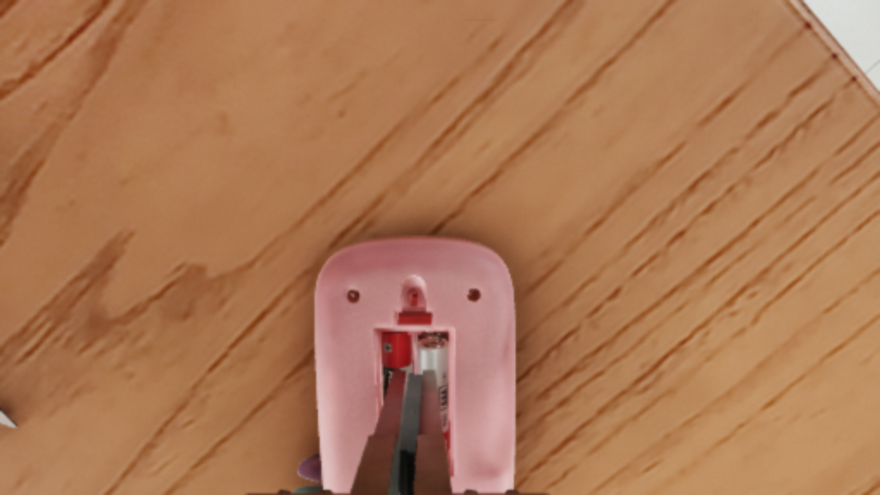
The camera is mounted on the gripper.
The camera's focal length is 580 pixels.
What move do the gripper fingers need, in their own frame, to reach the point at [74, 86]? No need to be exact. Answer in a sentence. The fingertips will meet the point at [74, 86] after a gripper-frame move of 11 centimeters to the left, 9 centimeters up and 3 centimeters forward.
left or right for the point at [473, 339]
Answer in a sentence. Relative to the gripper, the point at [473, 339] is on the right.
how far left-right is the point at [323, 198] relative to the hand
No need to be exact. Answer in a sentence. The lateral shift required before the jaws line up with the point at [323, 198] is 3 centimeters to the left.
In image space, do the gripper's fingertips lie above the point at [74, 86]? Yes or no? No.
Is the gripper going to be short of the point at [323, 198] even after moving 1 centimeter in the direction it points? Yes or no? Yes.
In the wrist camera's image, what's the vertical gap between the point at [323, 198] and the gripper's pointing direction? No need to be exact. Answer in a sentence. For the arm to point straight at the point at [323, 198], its up/down shift in the gripper's own frame is 6 centimeters up.
